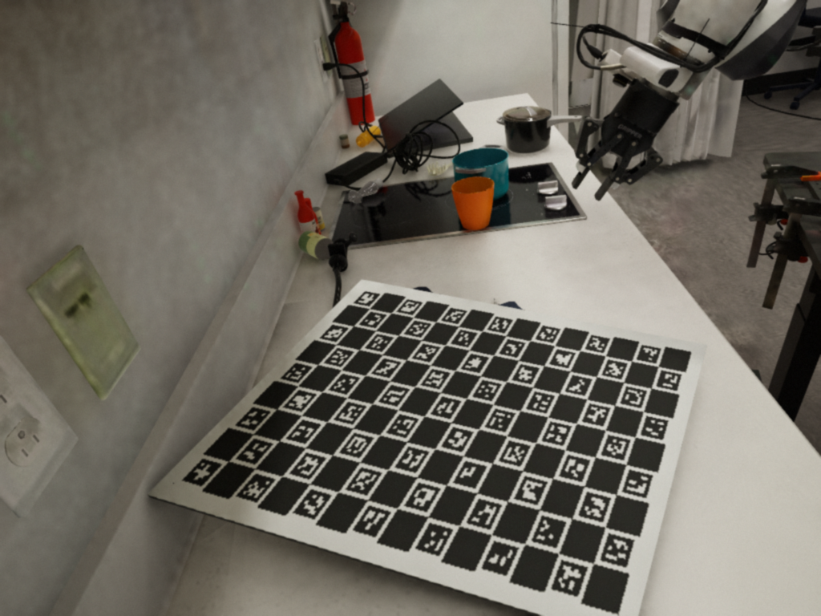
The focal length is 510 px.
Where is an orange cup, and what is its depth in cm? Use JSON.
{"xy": [466, 191], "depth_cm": 97.3}
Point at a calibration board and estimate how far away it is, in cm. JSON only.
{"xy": [406, 439], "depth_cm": 48.6}
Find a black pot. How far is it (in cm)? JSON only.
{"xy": [534, 141], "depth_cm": 123.5}
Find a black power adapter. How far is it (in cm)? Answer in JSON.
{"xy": [349, 172], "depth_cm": 125.7}
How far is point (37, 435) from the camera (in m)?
0.362
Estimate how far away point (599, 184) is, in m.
1.055
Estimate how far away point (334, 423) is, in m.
0.500
